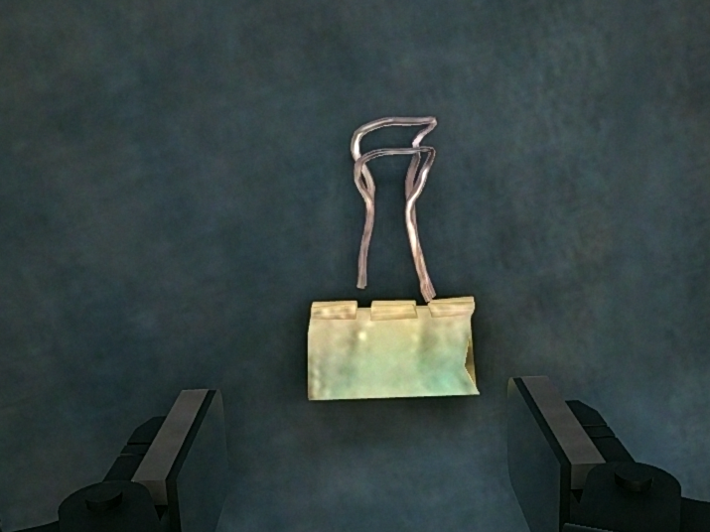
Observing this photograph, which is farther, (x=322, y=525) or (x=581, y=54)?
(x=322, y=525)

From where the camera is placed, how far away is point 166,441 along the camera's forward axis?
0.127 m

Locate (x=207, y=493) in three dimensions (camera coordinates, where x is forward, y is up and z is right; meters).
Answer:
(0.135, -0.039, -0.025)

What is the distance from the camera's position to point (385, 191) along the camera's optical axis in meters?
0.161

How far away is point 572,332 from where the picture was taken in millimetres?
167

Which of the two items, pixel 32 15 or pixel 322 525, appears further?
pixel 322 525

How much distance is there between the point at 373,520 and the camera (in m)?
0.179

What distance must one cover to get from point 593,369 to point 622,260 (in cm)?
2.4

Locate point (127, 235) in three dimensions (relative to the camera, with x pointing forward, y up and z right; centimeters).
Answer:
(16.3, 0.6, -4.7)

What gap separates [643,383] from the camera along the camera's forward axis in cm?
17.0

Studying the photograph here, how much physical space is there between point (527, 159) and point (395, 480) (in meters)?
0.076

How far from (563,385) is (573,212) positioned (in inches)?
1.48

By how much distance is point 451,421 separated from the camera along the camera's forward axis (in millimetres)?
173

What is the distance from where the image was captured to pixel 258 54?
15.4 centimetres

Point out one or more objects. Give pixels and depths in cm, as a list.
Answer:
- yellow binder clip (359, 356): 16.0 cm

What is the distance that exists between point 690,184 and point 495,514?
0.083 m

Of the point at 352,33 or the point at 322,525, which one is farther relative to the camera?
the point at 322,525

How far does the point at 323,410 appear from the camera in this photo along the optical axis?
172 mm
